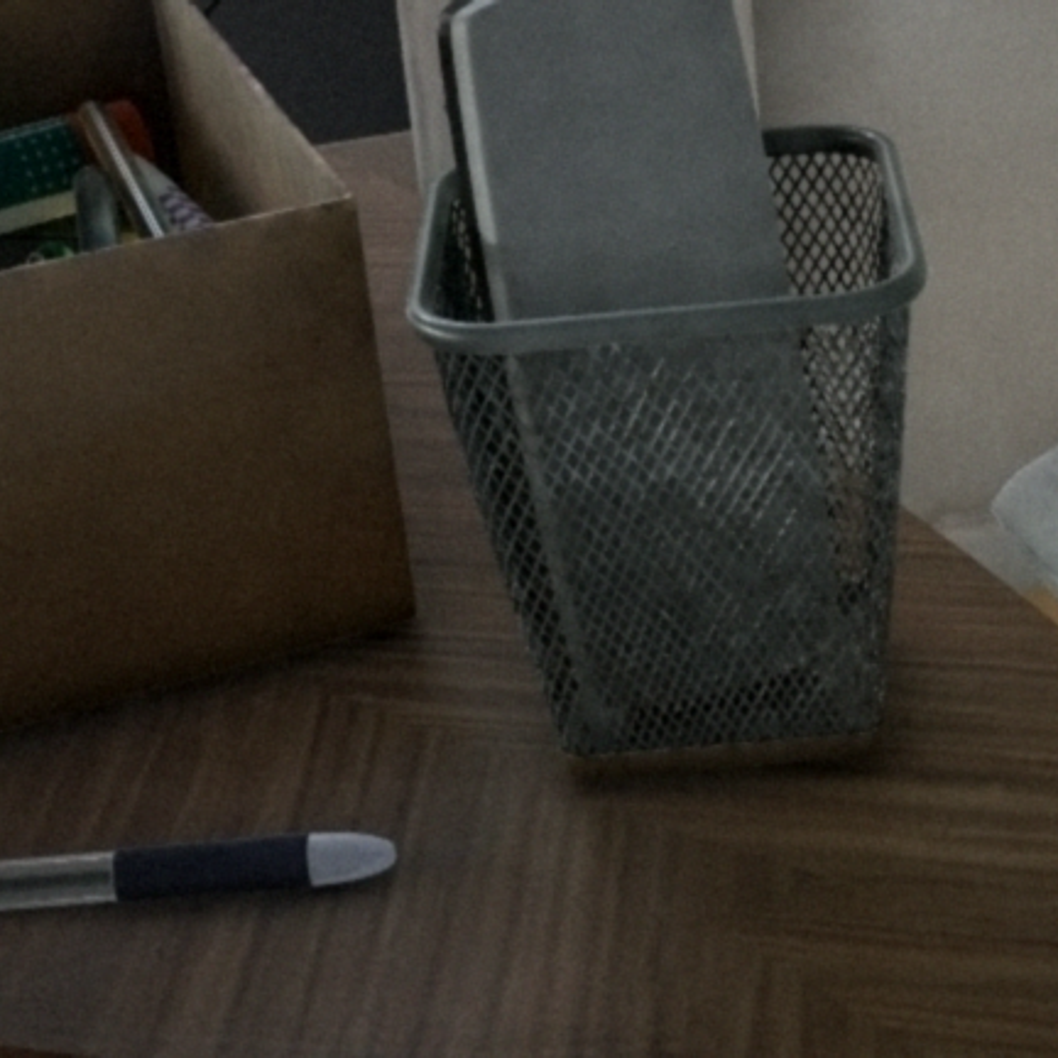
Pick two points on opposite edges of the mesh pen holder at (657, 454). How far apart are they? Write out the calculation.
Actual size ≈ 9.0 cm
Endpoints: (468, 471), (903, 434)
Apparent size = √((903 − 468)² + (471 − 434)²) = 437 px
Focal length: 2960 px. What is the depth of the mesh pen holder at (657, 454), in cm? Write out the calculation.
Depth = focal length × actual size ÷ apparent size = 2960 × 9.0 ÷ 437 = 61.0 cm
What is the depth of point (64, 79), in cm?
83.1
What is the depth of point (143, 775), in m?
0.636
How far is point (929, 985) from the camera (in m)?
0.544
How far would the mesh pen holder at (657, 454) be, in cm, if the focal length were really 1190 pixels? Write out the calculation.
Depth = focal length × actual size ÷ apparent size = 1190 × 9.0 ÷ 437 = 24.5 cm
